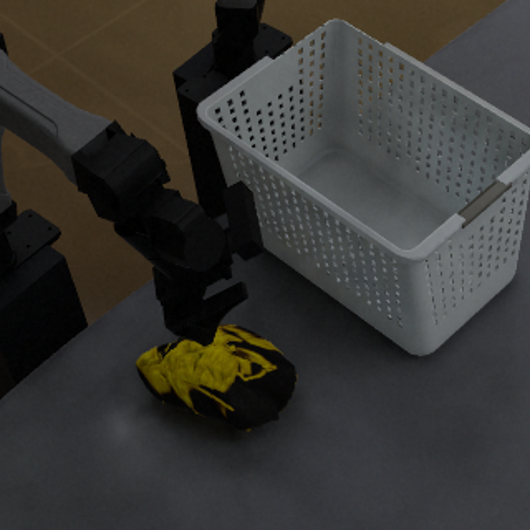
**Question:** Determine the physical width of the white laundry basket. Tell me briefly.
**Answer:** Maybe 1.4 feet.

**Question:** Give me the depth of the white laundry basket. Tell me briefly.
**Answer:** Estimated at 5.1 feet.

